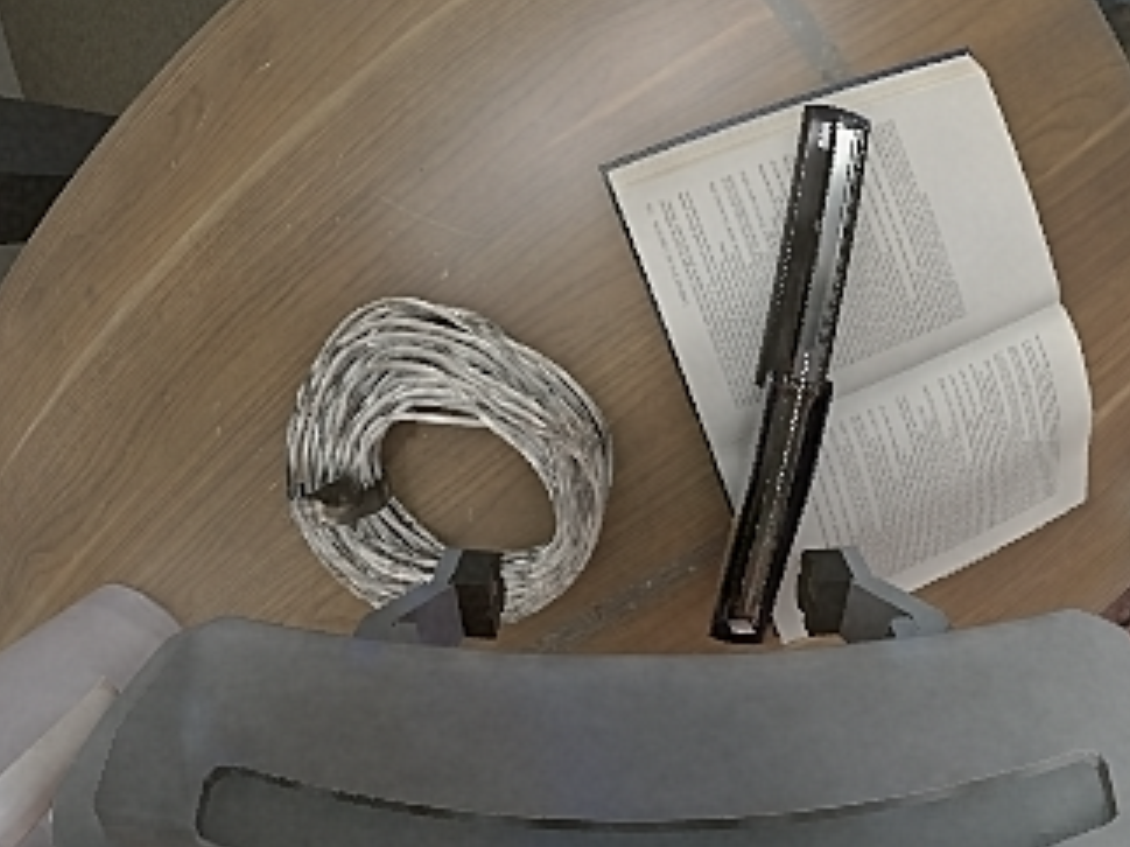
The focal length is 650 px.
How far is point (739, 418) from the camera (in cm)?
34.2
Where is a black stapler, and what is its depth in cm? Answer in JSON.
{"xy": [799, 386], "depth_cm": 30.9}
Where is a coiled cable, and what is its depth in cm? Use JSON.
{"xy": [481, 386], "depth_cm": 31.4}
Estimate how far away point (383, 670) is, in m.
0.099
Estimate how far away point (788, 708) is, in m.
0.093
